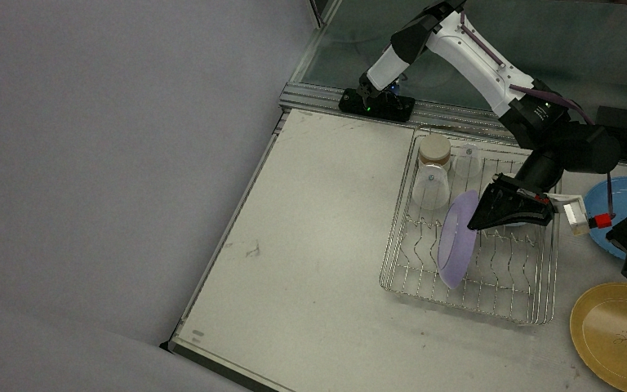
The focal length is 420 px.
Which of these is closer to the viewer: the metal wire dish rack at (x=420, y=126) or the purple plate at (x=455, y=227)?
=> the purple plate
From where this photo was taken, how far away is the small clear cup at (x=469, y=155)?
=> 91.4 centimetres
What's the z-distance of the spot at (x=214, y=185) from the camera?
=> 105.4 centimetres
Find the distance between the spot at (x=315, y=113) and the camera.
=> 119.9 centimetres
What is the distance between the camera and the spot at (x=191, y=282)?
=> 103.6 centimetres
